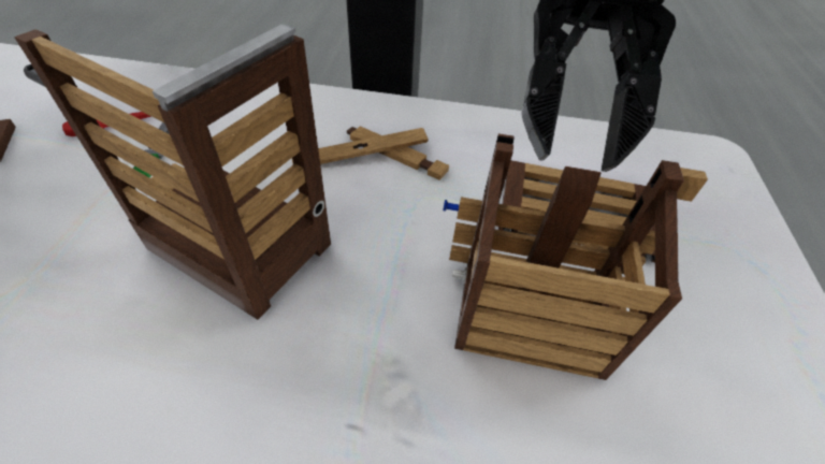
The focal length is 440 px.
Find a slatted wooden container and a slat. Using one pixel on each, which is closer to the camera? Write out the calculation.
Slatted wooden container: at (584, 319), depth ≈ 31.6 cm
Slat: at (409, 160), depth ≈ 53.3 cm
Comparison: 31.6 < 53.3
Answer: slatted wooden container
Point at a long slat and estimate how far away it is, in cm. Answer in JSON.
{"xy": [349, 150], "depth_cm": 53.5}
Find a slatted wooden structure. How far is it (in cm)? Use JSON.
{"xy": [231, 234], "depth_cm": 31.2}
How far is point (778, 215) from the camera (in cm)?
51.7
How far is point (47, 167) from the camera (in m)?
0.507
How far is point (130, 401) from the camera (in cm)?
34.3
